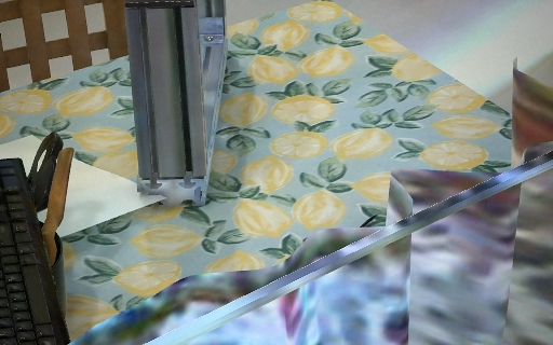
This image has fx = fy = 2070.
Query: does the camera sit more than 1 meter from the point at [9, 194]
Result: Yep.
Query: How much distance separates the camera from the point at [348, 139], in m?
Result: About 2.6 meters.
Query: Which is at a greater distance from the camera, the point at [148, 290] or the point at [488, 188]?
Result: The point at [148, 290].
Query: How far is the point at [476, 130] from where the picture was taken, in m?
Result: About 2.6 meters.
Query: How far away does the point at [112, 150] sit from the point where this was shot, in m?
Result: About 2.6 meters.
